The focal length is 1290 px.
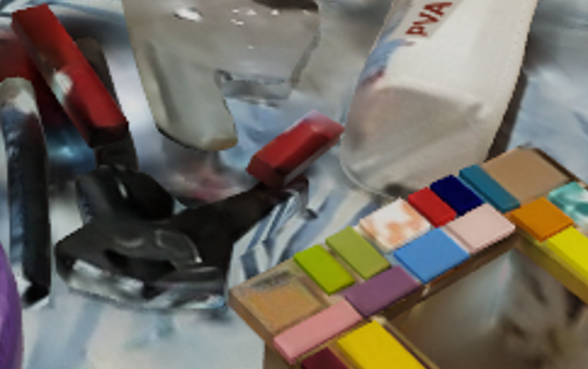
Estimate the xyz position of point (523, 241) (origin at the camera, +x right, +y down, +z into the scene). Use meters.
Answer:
(0.072, 0.018, 0.414)

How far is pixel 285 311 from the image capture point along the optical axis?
15.10 inches

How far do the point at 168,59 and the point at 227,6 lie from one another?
62 mm

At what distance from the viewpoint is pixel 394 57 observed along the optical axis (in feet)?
1.696

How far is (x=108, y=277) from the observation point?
0.479 metres

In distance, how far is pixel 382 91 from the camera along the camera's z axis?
512 mm

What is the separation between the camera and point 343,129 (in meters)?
0.542

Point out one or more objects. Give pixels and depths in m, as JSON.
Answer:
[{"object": "clear plastic packaging", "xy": [261, 6], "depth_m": 0.631}, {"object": "red handled tile nippers", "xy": [166, 265], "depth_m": 0.485}]

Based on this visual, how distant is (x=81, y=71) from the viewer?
1.782 ft

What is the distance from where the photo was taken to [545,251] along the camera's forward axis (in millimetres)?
409

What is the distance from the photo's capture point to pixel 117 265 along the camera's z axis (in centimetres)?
48.2

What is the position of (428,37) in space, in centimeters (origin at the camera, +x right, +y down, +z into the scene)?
(5.4, -5.9, 52.6)

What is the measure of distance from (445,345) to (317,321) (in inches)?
4.32
